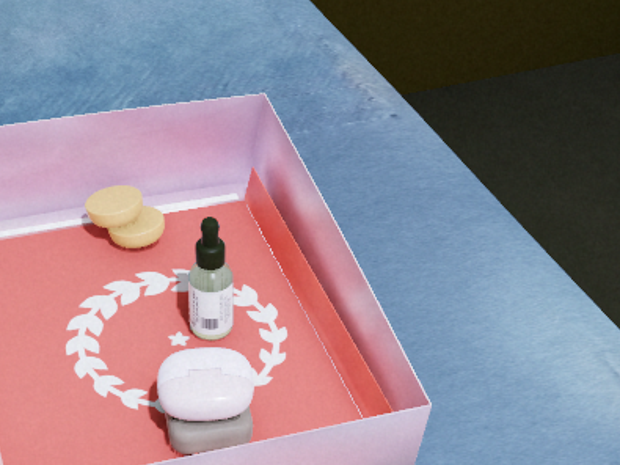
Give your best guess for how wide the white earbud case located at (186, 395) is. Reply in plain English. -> Maybe 54 millimeters.
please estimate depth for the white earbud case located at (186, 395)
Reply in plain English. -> It's roughly 664 millimeters from the lens.
